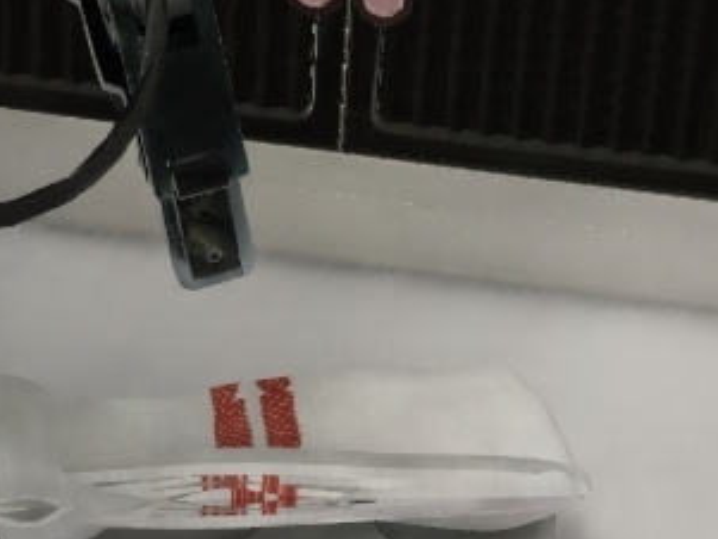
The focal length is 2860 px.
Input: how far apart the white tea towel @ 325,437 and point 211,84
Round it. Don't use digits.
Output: Seventeen centimetres
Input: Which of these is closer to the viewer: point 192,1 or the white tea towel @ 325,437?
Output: Point 192,1
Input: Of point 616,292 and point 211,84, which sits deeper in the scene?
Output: Point 616,292
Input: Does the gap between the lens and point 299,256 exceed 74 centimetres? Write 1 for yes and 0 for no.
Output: 1
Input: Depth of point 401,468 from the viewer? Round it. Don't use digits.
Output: Eighty-four centimetres
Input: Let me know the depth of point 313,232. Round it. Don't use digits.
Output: One hundred three centimetres
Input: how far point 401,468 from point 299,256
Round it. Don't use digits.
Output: Twenty-one centimetres
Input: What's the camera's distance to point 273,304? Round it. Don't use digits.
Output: One hundred one centimetres
